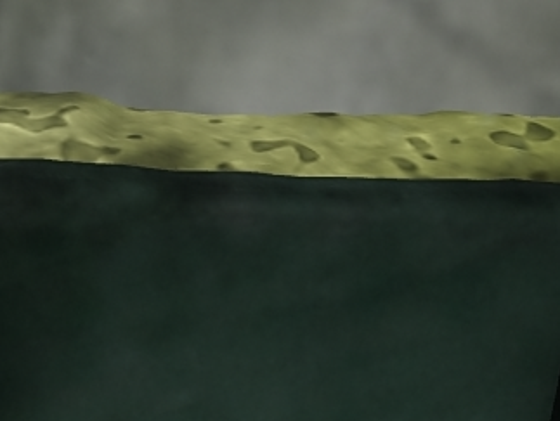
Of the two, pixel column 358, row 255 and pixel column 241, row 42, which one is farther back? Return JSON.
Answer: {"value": "pixel column 241, row 42"}
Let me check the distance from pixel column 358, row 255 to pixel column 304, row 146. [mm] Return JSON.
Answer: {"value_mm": 11}
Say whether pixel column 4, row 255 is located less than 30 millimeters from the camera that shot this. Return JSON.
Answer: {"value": false}
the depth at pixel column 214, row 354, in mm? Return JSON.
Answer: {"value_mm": 89}
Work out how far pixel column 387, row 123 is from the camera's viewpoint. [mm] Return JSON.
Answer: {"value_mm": 95}
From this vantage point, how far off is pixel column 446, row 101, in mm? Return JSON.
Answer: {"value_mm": 271}
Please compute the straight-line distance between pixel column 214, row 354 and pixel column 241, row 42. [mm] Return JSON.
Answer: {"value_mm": 177}
